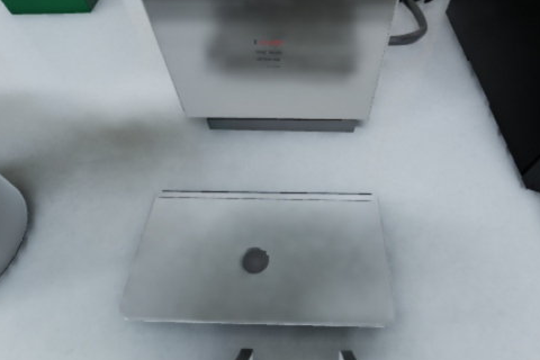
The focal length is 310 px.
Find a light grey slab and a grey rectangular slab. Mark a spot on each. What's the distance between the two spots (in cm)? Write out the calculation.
Light grey slab: pixel (244, 196), depth: about 24.6 cm
Grey rectangular slab: pixel (181, 249), depth: about 22.2 cm
Offset in the image plane: about 5.6 cm
Depth offset = 24.6 - 22.2 = 2.4 cm
Distance = sqrt(offset in the image plane^2 + depth offset^2) = sqrt(5.6^2 + 2.4^2) = 6.1 cm
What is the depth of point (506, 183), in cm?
28.3
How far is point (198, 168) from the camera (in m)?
0.295
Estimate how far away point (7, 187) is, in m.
0.253
